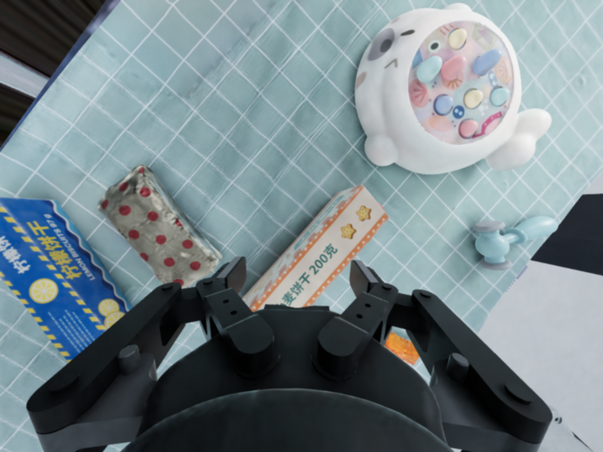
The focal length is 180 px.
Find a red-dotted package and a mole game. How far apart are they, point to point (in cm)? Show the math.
Red-dotted package: pixel (142, 194), depth ≈ 20.6 cm
Mole game: pixel (414, 107), depth ≈ 22.1 cm
Gap across the image ≈ 33.3 cm
Depth gap = 22.1 − 20.6 = 1.5 cm
Distance = √(gap across the image² + depth gap²) = √(33.3² + 1.5²) = 33.3 cm
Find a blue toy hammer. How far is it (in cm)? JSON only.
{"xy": [496, 249], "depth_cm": 26.6}
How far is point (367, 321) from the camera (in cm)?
7.0
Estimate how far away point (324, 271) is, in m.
0.192
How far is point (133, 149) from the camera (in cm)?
23.7
